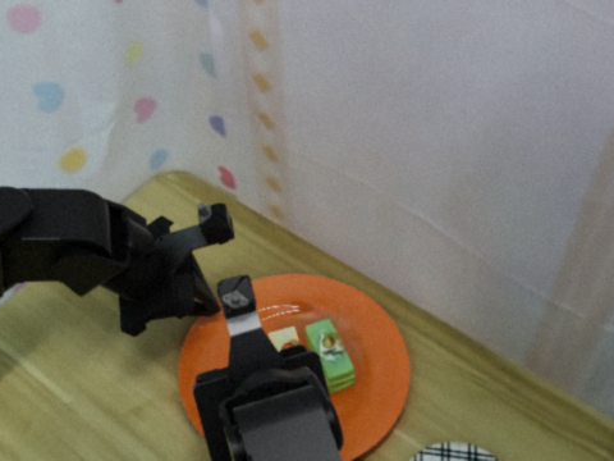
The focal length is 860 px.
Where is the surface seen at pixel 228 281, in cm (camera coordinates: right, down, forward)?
(-6.0, 3.8, 65.5)

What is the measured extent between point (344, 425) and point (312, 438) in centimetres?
25.0

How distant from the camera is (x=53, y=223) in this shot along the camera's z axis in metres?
0.706

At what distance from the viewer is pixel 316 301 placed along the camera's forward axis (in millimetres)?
894

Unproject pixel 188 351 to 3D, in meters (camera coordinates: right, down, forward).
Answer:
(-0.118, 0.120, 0.856)

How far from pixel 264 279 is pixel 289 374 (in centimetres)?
27.7

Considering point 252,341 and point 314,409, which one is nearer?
point 314,409

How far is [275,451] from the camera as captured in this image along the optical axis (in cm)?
55.8

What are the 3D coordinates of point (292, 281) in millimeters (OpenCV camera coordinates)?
(-15, 53, 906)

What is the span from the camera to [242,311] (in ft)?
2.162

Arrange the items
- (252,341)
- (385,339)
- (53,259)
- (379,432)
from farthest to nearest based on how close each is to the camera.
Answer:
(385,339) > (379,432) > (53,259) > (252,341)

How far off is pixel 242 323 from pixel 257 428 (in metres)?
0.116

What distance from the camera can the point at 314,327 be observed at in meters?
0.850

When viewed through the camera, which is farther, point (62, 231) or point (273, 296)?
point (273, 296)

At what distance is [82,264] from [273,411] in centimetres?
23.3

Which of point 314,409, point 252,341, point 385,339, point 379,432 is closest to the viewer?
point 314,409

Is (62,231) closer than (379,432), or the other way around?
(62,231)

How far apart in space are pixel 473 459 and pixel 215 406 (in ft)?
0.870

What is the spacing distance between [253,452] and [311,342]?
0.288 metres

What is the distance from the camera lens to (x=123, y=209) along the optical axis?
0.768 m

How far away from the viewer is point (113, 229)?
2.507 feet

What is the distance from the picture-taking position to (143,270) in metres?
0.760

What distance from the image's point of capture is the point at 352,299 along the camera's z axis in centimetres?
89.0
